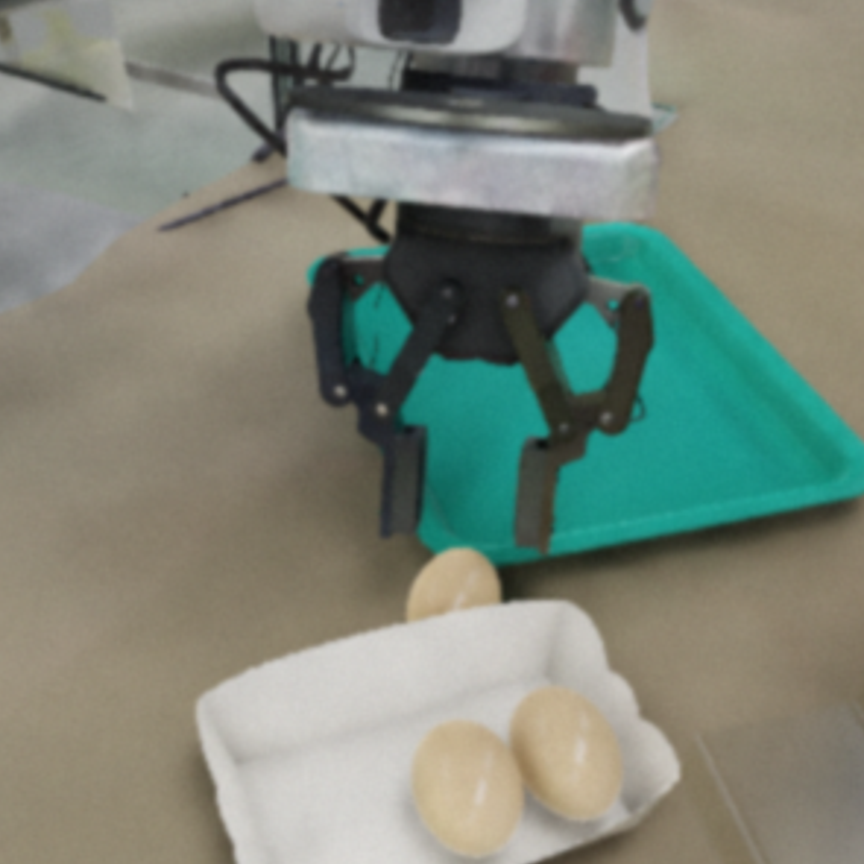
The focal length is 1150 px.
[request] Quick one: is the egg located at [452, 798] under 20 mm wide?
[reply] no
